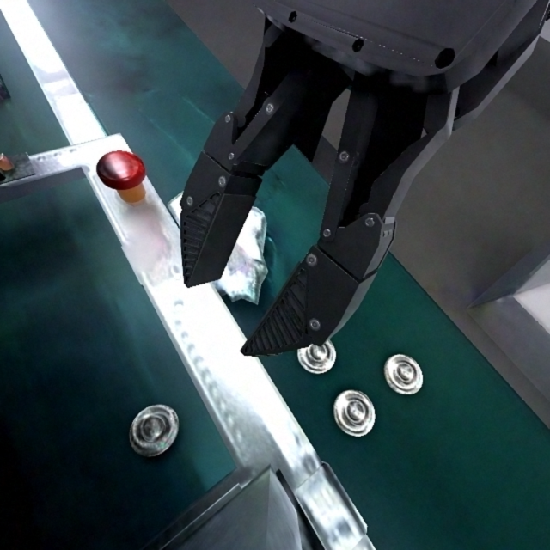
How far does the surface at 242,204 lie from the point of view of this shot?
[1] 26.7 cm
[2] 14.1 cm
2

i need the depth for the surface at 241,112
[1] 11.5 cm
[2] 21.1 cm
1

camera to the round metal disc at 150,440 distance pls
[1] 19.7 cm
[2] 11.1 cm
1

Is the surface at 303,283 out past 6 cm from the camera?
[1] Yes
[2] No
1

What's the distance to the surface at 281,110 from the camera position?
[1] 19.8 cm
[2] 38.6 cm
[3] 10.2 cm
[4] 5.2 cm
3

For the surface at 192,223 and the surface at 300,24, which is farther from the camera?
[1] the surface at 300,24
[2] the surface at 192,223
2

